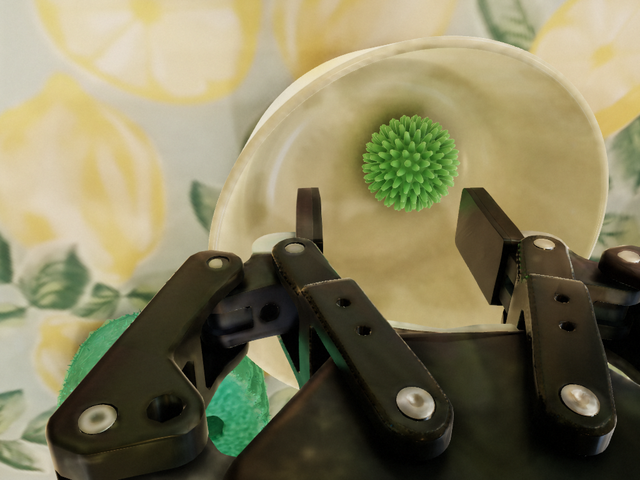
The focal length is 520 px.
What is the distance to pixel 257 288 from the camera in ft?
0.397

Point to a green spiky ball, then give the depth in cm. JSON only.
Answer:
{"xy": [424, 163], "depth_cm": 19.4}

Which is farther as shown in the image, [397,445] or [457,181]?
[457,181]

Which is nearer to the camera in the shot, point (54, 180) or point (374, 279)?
point (54, 180)

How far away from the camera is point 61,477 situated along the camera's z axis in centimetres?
8.3

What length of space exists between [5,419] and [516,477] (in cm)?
27.2

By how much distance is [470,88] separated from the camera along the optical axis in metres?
0.205

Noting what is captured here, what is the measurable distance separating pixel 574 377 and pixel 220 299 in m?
0.071

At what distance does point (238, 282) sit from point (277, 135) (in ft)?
0.332

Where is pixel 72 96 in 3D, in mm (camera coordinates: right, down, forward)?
(-93, -54, 194)

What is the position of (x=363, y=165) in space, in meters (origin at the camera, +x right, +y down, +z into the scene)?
(0.018, -0.030, 0.211)

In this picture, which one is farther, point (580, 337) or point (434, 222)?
point (434, 222)

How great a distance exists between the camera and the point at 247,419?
0.246m

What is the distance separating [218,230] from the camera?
0.161 m

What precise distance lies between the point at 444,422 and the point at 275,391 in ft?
0.759

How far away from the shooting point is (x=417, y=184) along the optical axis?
199mm

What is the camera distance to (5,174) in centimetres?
20.3

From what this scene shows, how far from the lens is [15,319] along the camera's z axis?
0.773 ft
